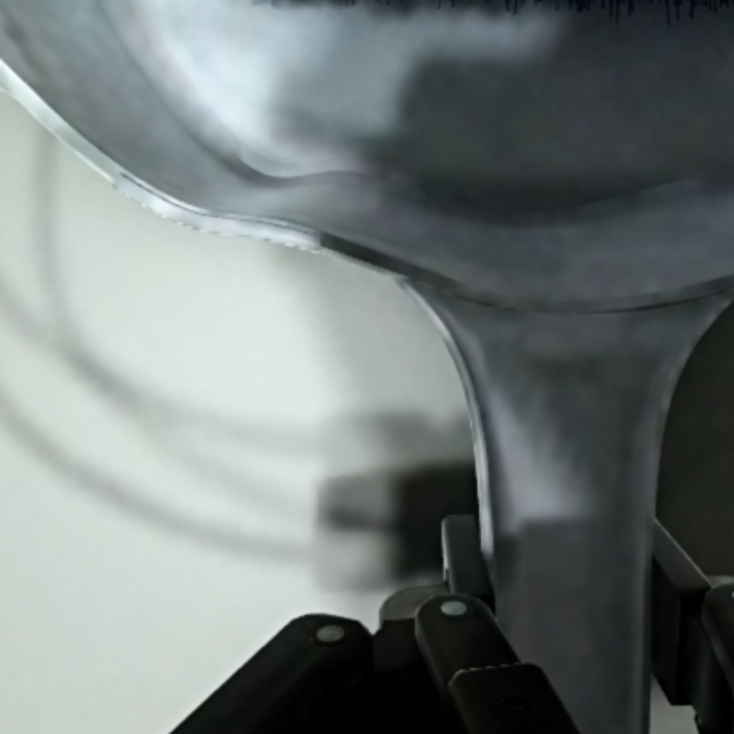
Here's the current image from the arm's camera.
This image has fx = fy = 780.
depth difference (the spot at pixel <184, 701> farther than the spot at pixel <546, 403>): 60mm
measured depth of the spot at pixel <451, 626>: 112mm
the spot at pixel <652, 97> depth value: 186mm
